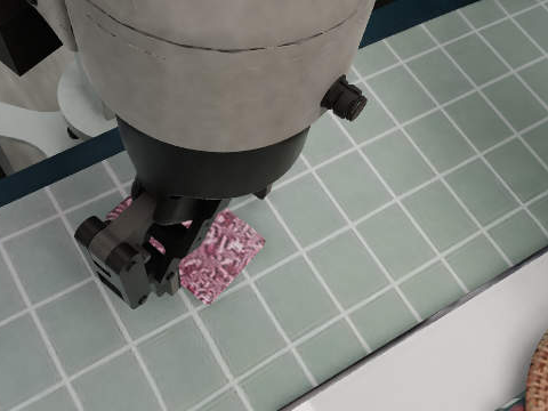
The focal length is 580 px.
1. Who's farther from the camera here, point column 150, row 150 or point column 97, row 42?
point column 150, row 150
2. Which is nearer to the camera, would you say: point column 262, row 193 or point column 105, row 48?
point column 105, row 48
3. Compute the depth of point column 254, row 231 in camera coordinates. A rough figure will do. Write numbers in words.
fourteen inches
